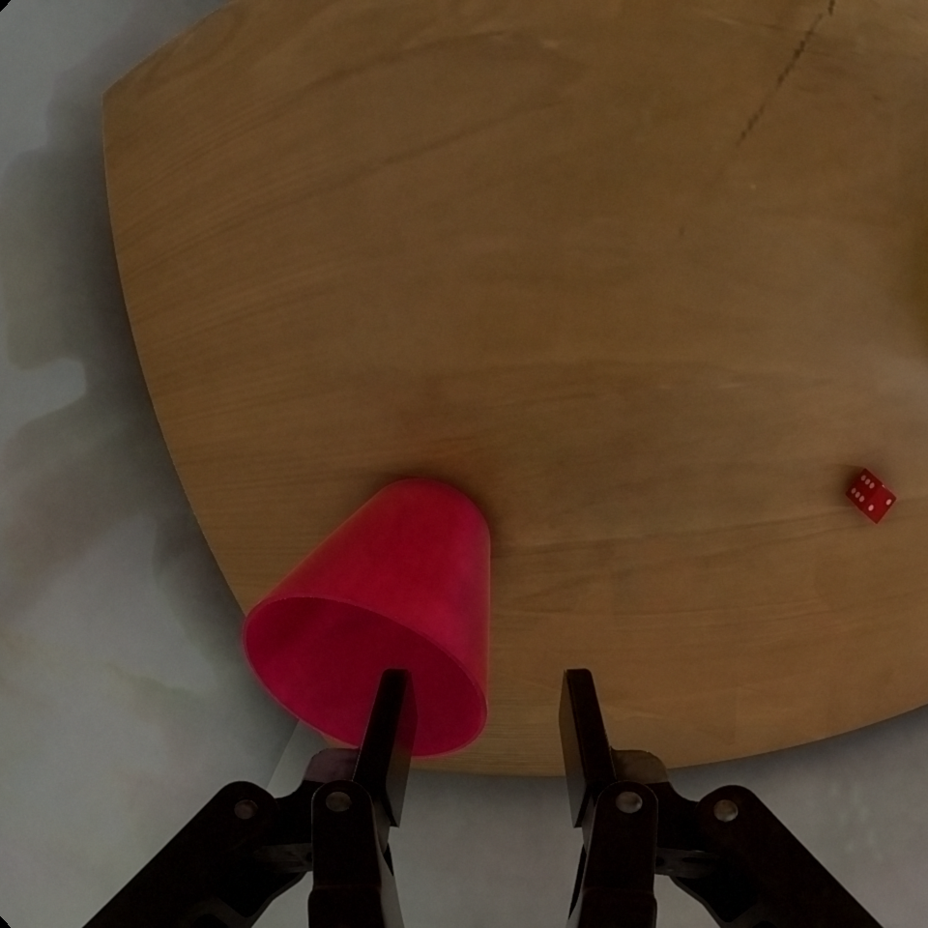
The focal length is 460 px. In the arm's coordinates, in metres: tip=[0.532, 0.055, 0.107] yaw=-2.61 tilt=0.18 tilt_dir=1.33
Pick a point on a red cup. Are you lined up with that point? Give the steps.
Red cup: pixel (301, 638)
Going straight down, the gripper lands at: (515, 528)
Gap right in the image: about -0.072 m
Gap up in the image: about -0.016 m
Image right, in the arm's axes = (cos(yaw), sin(yaw)) = (cos(-2.61), sin(-2.61)) = (-0.862, -0.507)
Image up, in the arm's axes = (-sin(yaw), cos(yaw)) = (0.507, -0.862)
Move = gap right * image right + gap up * image up = -0.072 * (-0.862, -0.507) + (-0.016) * (0.507, -0.862) = (0.054, 0.050) m
Target = tip + move = (0.532, 0.055) + (0.054, 0.050) = (0.586, 0.105) m
Length of the move = sqrt(0.054^2 + 0.050^2) = 0.074 m
Lined up (within 0.02 m)? 0.074 >= 0.02, so no
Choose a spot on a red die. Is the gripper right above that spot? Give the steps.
Red die: pixel (878, 496)
Going straight down, the gripper lands at: (515, 528)
Gap right in the image: about 0.152 m
Gap up in the image: about 0.030 m
Image right, in the arm's axes = (cos(yaw), sin(yaw)) = (cos(-2.61), sin(-2.61)) = (-0.862, -0.507)
Image up, in the arm's axes = (-sin(yaw), cos(yaw)) = (0.507, -0.862)
Move = gap right * image right + gap up * image up = 0.152 * (-0.862, -0.507) + 0.030 * (0.507, -0.862) = (-0.116, -0.103) m
Target = tip + move = (0.532, 0.055) + (-0.116, -0.103) = (0.416, -0.048) m
Length of the move = sqrt((-0.116)^2 + (-0.103)^2) = 0.155 m
Lined up (within 0.02 m)? 0.155 >= 0.02, so no
